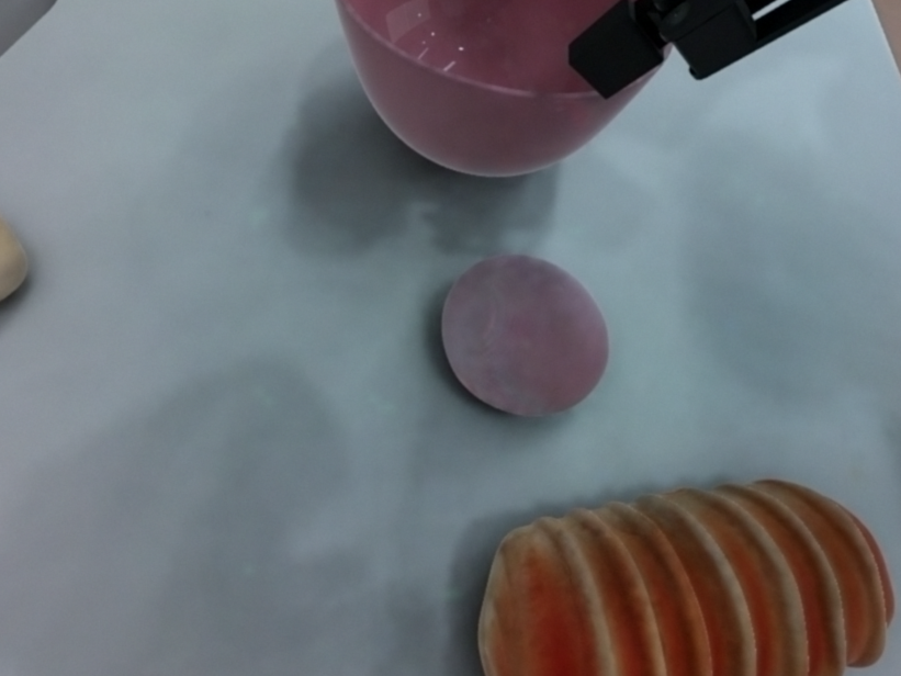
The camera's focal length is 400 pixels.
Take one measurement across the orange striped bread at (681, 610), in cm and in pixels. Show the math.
Actual span ≈ 13.4 cm
Edges: (479, 651), (887, 569)
Apparent span = sqrt((887 - 479)^2 + (651 - 569)^2) = 416 px
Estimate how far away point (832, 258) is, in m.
0.235
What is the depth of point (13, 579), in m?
0.129
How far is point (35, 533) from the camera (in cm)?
13.4
